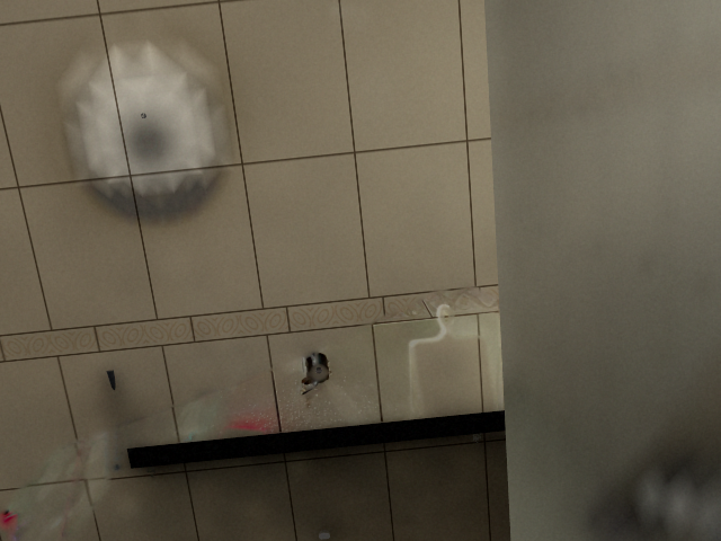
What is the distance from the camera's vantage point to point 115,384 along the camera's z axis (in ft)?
5.636

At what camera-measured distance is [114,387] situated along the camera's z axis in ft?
5.637
